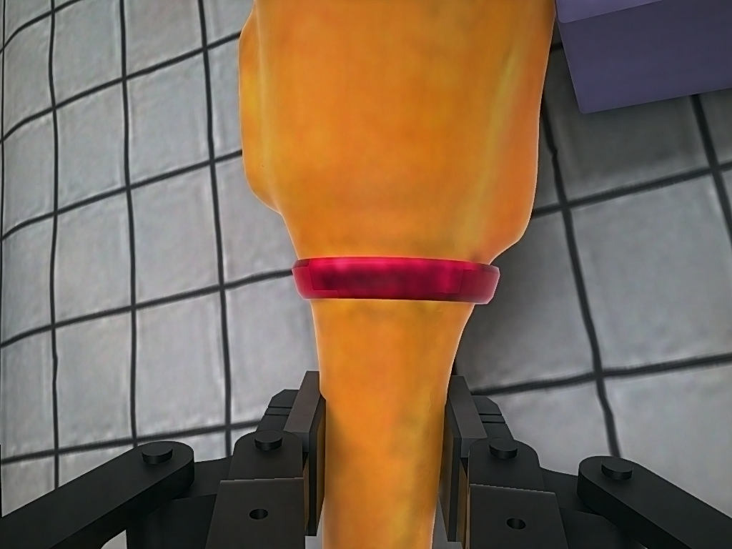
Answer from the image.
<question>Give me the depth of pixel x=453, y=128. In cm, please. No need to be exact. Return JSON.</question>
<answer>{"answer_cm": 12}</answer>
<question>Roughly how far is pixel x=590, y=15 from pixel x=286, y=495 in the actual scene, in cm? No need to be exact. Return JSON.</question>
<answer>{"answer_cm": 11}</answer>
<question>checking depth order, pixel x=570, y=4 or pixel x=653, y=541 nearer the camera? Return JSON.</question>
<answer>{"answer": "pixel x=653, y=541"}</answer>
<question>Which is the closer of the two, pixel x=104, y=471 or pixel x=590, y=15? Return JSON.</question>
<answer>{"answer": "pixel x=104, y=471"}</answer>
<question>the depth at pixel x=426, y=261, in cm? No need to be exact. Return JSON.</question>
<answer>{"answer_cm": 12}</answer>
<question>Depth reading at pixel x=286, y=495, in cm? No need to be exact. Return JSON.</question>
<answer>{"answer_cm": 9}</answer>
<question>How long would a straight line from pixel x=570, y=4 to pixel x=653, y=541 be, in cm? No need to be exact. Return JSON.</question>
<answer>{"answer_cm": 10}</answer>
<question>Find the distance between pixel x=453, y=128 and pixel x=104, y=471. In cm, please. No need to be exact. Return JSON.</question>
<answer>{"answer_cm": 9}</answer>
